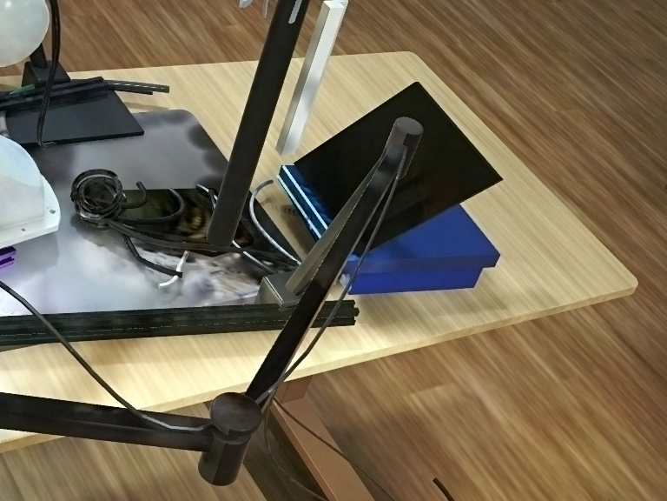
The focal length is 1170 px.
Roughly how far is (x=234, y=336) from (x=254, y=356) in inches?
1.63

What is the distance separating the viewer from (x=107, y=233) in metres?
1.590

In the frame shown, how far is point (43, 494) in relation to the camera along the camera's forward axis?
7.195 ft

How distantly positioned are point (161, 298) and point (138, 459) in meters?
0.889

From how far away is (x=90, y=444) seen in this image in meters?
2.318

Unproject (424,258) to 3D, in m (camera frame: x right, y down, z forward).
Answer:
(0.130, 0.012, 1.667)

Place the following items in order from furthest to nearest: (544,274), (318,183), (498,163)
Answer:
(498,163) > (544,274) > (318,183)

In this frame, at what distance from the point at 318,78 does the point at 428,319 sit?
480 millimetres

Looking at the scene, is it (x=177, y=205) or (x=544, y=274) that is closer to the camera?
(x=177, y=205)

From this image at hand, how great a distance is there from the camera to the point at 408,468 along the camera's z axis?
2528mm

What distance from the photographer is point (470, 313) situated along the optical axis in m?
1.712

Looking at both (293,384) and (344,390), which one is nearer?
(293,384)

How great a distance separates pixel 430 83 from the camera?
220.9 cm

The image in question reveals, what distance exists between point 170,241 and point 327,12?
0.470 metres

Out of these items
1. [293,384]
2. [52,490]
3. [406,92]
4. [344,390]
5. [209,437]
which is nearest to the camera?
[209,437]

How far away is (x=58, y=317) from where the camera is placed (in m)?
1.407

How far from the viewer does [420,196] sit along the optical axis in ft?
5.034

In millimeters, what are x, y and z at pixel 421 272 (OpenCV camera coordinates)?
(128, 32, 1688)

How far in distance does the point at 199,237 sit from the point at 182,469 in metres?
0.854

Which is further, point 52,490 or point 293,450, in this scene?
point 293,450

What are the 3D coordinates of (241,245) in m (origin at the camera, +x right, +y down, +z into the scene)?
(-0.130, -0.007, 1.644)

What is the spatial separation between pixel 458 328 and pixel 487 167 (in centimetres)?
31.3

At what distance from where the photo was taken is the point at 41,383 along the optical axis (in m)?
1.373
